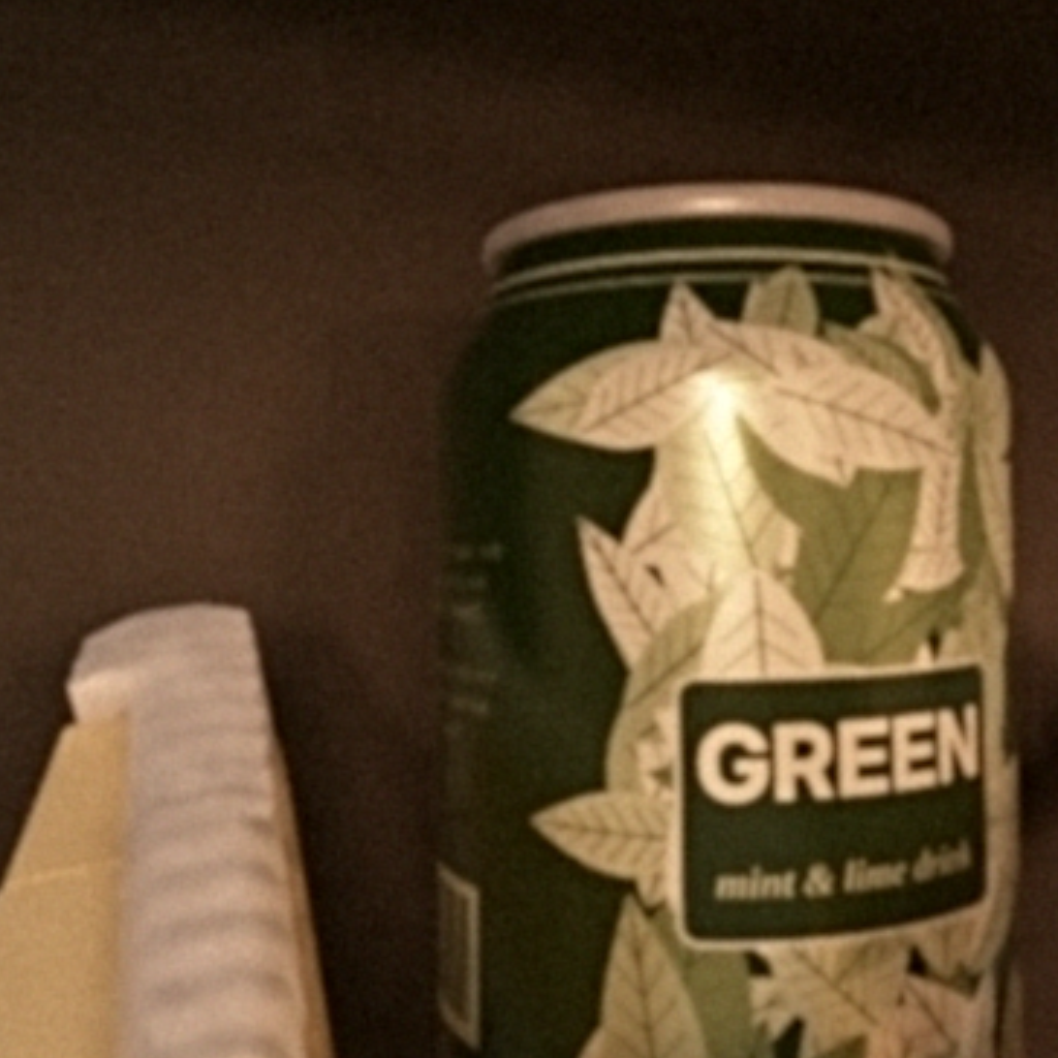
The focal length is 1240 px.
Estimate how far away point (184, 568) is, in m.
0.179
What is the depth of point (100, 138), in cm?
18.1
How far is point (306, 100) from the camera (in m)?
0.181
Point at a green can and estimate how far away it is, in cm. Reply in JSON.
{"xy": [704, 1004], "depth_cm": 11.2}
